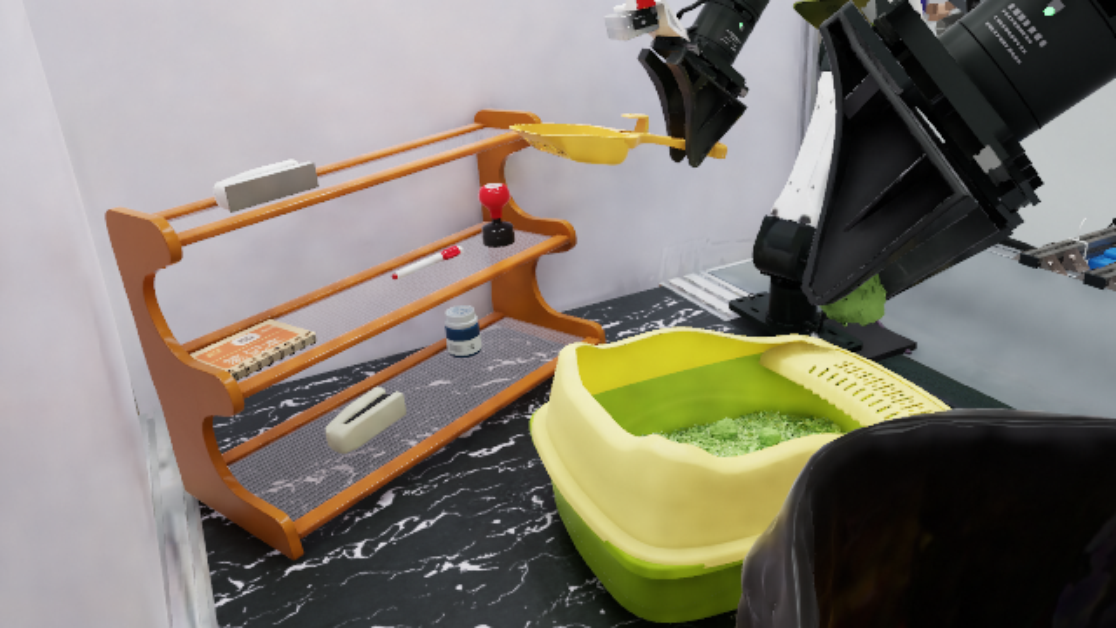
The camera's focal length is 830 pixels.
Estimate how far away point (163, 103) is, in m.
0.944
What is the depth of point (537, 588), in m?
0.704
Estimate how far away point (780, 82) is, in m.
1.325
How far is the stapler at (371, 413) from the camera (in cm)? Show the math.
Real span ≈ 9.8 cm
Edge pixels: (327, 444), (400, 393)
Apparent span = √((400 - 327)² + (444 - 393)²) = 89 px
Depth = focal length × real span / apparent span = 830 × 9.8 / 89 = 91.4 cm
